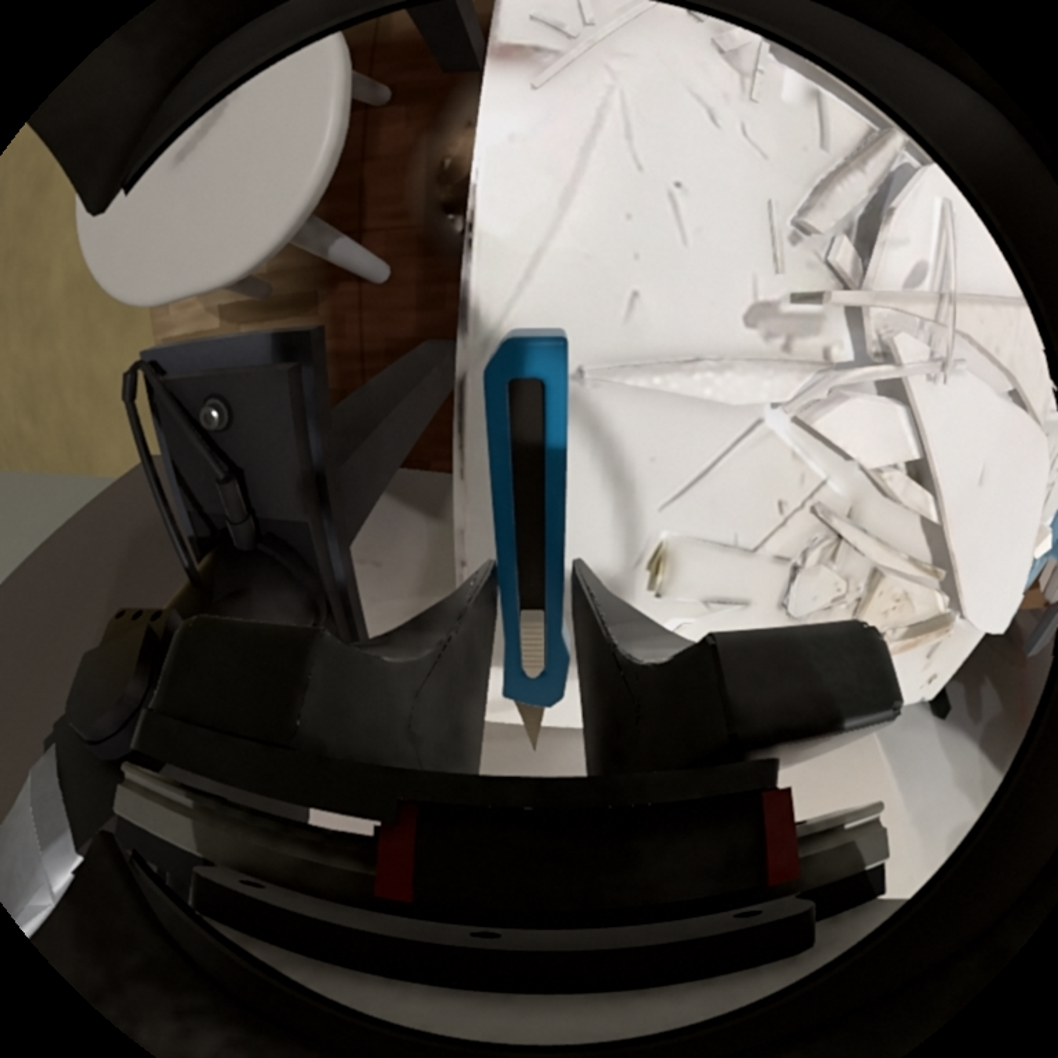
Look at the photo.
**How wide must the gripper open to fit around the blue utility knife (millimetres)? Leave out the unit.**
20

**how far away is the white scrap from the camera in this shot
Answer in millimetres. Leave out the unit.**
104

